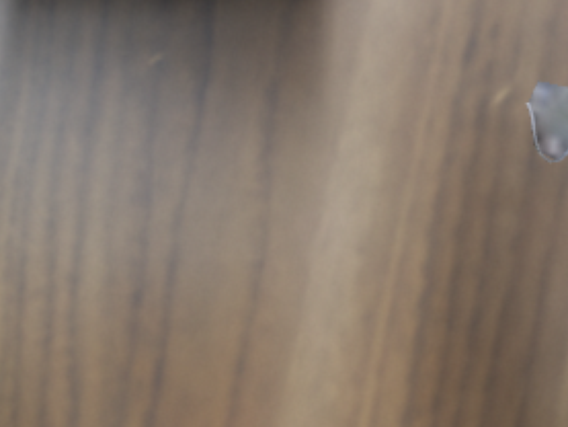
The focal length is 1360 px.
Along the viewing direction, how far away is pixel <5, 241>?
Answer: 27.7 cm.
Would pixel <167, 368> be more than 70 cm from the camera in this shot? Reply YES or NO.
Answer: NO.
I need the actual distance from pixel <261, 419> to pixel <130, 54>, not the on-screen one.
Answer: 8.0 cm.
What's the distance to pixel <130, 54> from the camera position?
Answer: 27.9 cm.
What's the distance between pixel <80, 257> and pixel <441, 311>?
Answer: 7.6 cm.
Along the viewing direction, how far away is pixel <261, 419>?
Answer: 28.4 cm.
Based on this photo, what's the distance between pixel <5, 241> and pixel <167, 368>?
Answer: 4.2 cm.
